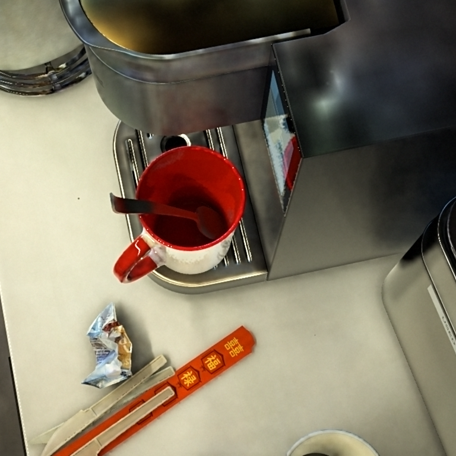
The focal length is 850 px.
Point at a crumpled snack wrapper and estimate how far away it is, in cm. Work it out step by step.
Location: (113, 364)
Opposite edges: (105, 387), (114, 308)
Size in pixels = √((114 - 105)² + (387 - 308)²) = 80 px
True size ≈ 7.3 cm
Depth = focal length · true size / size in pixels = 850 · 7.3 / 80 = 77.6 cm
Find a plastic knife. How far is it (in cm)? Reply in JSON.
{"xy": [127, 421], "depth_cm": 78.7}
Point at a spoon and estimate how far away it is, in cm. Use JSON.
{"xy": [208, 217], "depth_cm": 78.5}
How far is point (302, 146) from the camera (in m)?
0.520
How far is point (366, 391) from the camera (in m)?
0.803
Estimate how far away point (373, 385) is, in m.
0.804
